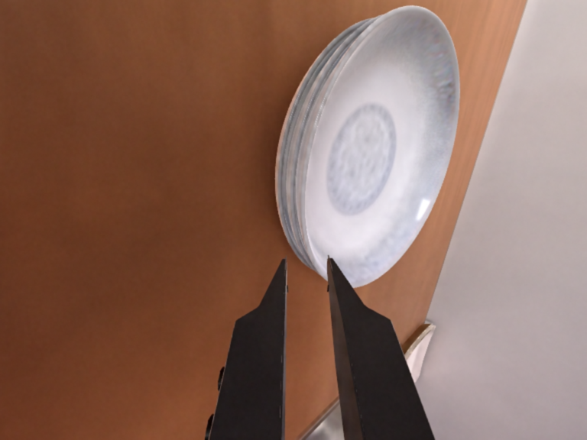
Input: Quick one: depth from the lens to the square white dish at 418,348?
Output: 695 mm
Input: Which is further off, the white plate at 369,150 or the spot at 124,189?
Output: The white plate at 369,150
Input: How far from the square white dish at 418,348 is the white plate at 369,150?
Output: 706 mm
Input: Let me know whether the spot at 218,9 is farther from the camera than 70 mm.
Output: Yep
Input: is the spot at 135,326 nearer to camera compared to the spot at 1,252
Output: Nope
